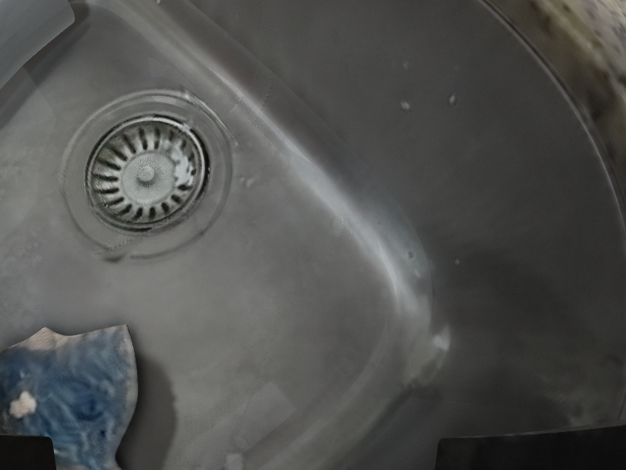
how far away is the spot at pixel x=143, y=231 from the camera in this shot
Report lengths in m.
0.25 m
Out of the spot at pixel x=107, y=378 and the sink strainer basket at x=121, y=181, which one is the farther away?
The sink strainer basket at x=121, y=181
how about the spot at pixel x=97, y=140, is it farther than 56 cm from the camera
No
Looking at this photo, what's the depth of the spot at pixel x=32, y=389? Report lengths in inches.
8 in
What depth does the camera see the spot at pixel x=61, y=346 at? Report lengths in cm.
21 cm
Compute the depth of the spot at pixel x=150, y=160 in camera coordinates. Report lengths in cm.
28 cm
